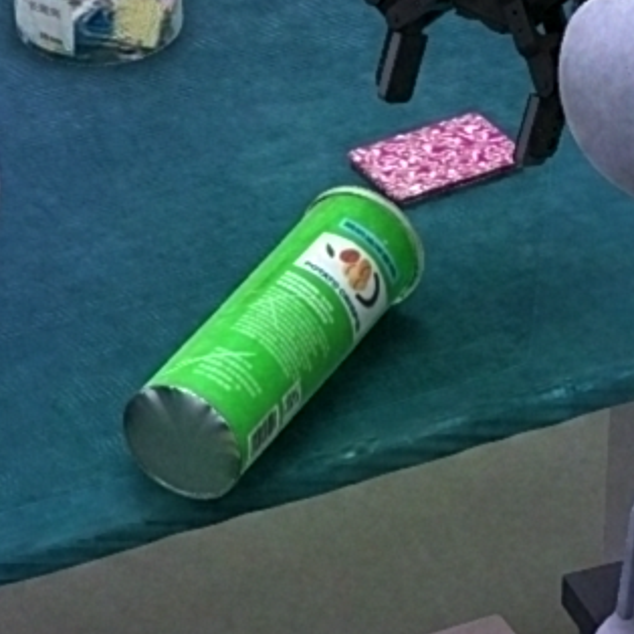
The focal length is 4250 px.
(1) What's the camera depth reading for the pink patterned rectangle at [465, 134]? Answer in a sentence.
Solution: The pink patterned rectangle at [465, 134] has a depth from the camera of 8.0 feet.
(2) Seen from the camera, which is farther off, the green chips can at [164, 425] or the plastic jar at [89, 21]? Answer in a sentence.
Solution: Depth comparison of the green chips can at [164, 425] and the plastic jar at [89, 21]: the farther is the plastic jar.
(3) Depth reading at the spot at pixel [626, 406]? Answer in a sentence.
Solution: The distance from the camera to the spot at pixel [626, 406] is 9.2 feet.
(4) How much larger is the depth of the spot at pixel [544, 59] than that of the spot at pixel [602, 69]? Answer in a sentence.
Solution: The additional distance from the camera to the spot at pixel [544, 59], beyond the spot at pixel [602, 69], is 1.1 feet.
(5) Estimate the real-world distance between the green chips can at [164, 425] and the spot at pixel [544, 59]. Answer in a sentence.
Solution: Between the green chips can at [164, 425] and the spot at pixel [544, 59], the distance is 0.9 feet.
